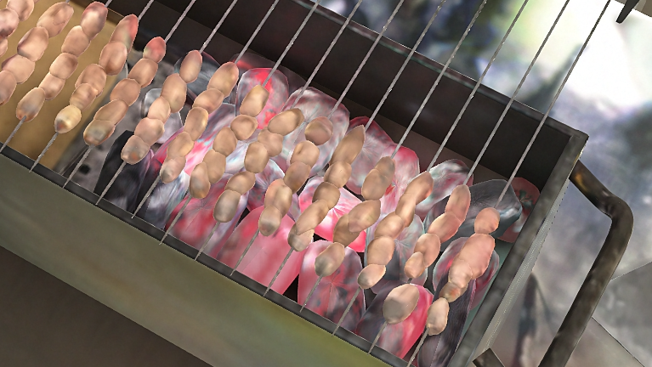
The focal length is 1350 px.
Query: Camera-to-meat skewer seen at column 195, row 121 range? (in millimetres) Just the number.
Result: 812
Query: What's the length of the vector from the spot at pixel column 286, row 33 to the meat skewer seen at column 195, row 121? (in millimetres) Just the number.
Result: 126
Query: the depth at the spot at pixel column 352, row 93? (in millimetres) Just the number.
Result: 934
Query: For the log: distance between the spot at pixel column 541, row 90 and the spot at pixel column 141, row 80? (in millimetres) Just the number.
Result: 415
